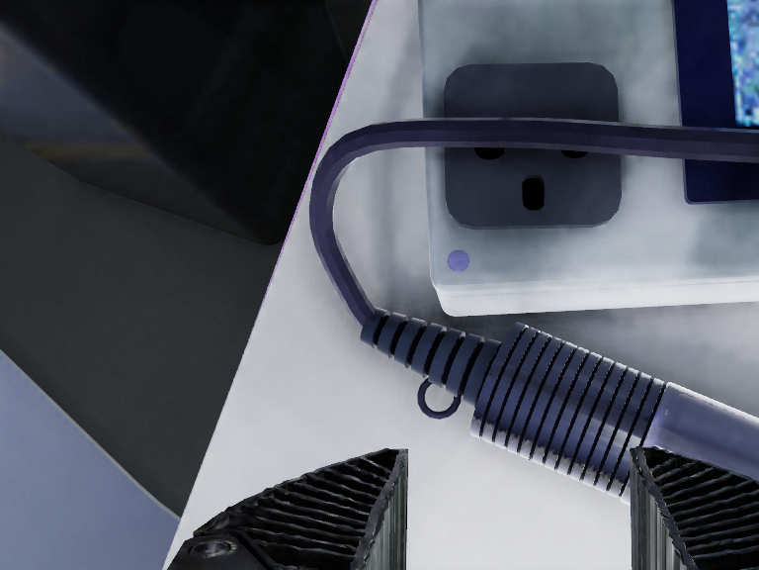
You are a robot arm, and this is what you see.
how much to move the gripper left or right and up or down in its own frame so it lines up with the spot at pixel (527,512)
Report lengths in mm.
right: 4 mm; down: 39 mm

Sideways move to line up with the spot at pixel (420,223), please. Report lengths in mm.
left: 27 mm

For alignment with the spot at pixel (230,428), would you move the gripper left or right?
left

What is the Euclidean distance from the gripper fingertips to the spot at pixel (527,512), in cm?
11.5 cm

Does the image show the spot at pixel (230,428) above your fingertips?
yes

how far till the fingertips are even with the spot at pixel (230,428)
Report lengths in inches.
4.4 in

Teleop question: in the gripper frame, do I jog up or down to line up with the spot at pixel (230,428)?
down

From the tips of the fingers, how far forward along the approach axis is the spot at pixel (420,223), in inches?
5.1 in

